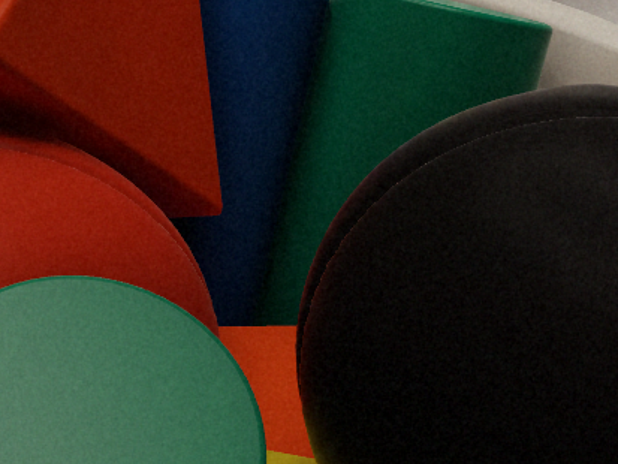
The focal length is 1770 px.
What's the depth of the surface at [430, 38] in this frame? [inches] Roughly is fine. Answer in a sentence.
The surface at [430, 38] sits 9 in from the camera.
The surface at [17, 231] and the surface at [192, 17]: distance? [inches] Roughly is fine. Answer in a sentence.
In the real scene, the surface at [17, 231] and the surface at [192, 17] are separated by 2 in, point to point.
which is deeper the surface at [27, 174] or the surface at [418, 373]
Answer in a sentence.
Comparing the surface at [418, 373] and the surface at [27, 174], the more distant object is the surface at [27, 174].
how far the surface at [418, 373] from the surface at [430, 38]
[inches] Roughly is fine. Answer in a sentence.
Measured point to point, the surface at [418, 373] and the surface at [430, 38] are 3 in apart.
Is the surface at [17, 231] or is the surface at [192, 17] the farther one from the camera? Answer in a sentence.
Measured from the camera, the farther of the surface at [17, 231] and the surface at [192, 17] is the surface at [192, 17].
